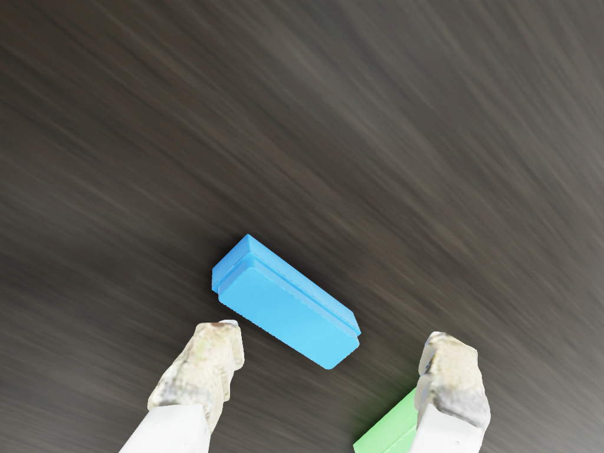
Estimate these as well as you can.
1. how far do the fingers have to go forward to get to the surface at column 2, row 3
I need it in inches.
1.3
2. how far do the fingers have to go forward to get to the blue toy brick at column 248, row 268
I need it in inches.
0.5
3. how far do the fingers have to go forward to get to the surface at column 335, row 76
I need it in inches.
1.7
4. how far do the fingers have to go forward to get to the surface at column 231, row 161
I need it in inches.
1.3
